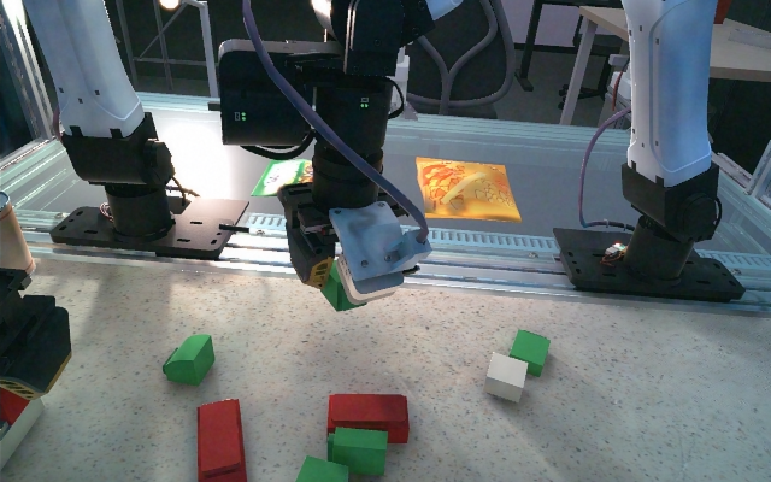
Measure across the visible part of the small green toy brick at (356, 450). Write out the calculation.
Actual size ~ 4.3 cm
Opposite edges: (327, 448), (386, 453)
Apparent size = sqrt((386 - 327)**2 + (453 - 448)**2) = 59 px
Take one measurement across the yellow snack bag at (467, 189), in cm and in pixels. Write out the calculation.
Actual size ~ 13.5 cm
Opposite edges: (420, 187), (511, 192)
Apparent size = sqrt((511 - 420)**2 + (192 - 187)**2) = 91 px
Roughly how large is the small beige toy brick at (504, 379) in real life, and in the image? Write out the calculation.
Actual size ~ 3.7 cm
Opposite edges: (499, 397), (512, 357)
Apparent size = sqrt((512 - 499)**2 + (397 - 357)**2) = 42 px
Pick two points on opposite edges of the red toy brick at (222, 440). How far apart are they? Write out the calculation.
Actual size ~ 3.2 cm
Opposite edges: (197, 441), (243, 440)
Apparent size = sqrt((243 - 197)**2 + (441 - 440)**2) = 46 px
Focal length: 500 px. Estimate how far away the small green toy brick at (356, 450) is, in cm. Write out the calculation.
Depth = focal length * actual size / apparent size = 500 * 4.3 / 59 = 36.4 cm
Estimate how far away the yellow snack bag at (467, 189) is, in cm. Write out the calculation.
Depth = focal length * actual size / apparent size = 500 * 13.5 / 91 = 74.2 cm
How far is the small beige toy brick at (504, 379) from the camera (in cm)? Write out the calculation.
Depth = focal length * actual size / apparent size = 500 * 3.7 / 42 = 44.0 cm
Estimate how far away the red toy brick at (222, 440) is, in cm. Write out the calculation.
Depth = focal length * actual size / apparent size = 500 * 3.2 / 46 = 34.8 cm
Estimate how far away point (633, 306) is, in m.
0.579
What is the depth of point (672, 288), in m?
0.573
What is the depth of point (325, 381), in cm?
44.8
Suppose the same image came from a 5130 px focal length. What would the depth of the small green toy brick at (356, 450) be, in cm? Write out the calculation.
Depth = focal length * actual size / apparent size = 5130 * 4.3 / 59 = 373.9 cm
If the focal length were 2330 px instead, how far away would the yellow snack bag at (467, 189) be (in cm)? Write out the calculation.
Depth = focal length * actual size / apparent size = 2330 * 13.5 / 91 = 345.7 cm
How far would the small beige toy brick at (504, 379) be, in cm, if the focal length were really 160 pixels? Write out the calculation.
Depth = focal length * actual size / apparent size = 160 * 3.7 / 42 = 14.1 cm
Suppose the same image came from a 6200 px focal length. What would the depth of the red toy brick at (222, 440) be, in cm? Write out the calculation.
Depth = focal length * actual size / apparent size = 6200 * 3.2 / 46 = 431.3 cm
